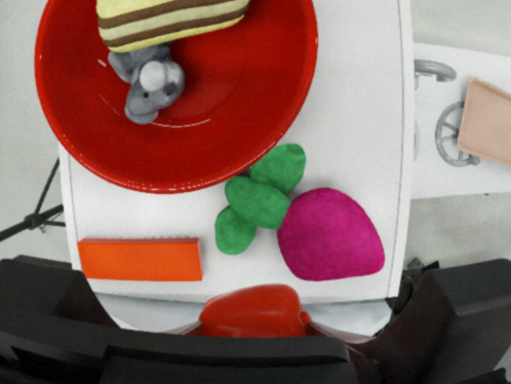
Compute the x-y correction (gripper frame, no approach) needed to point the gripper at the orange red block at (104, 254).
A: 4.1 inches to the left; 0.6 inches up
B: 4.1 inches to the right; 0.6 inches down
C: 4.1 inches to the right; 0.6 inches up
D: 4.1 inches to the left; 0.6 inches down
D
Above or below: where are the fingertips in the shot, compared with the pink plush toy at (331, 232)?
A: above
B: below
B
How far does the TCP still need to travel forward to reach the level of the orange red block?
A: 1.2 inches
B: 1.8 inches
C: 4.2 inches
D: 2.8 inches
D
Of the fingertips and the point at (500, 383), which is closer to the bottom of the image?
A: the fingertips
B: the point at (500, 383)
B
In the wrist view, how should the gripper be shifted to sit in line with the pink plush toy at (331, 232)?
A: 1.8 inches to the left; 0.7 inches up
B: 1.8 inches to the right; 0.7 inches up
B
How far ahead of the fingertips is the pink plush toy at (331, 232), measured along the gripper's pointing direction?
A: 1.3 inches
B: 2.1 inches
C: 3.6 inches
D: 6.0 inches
B
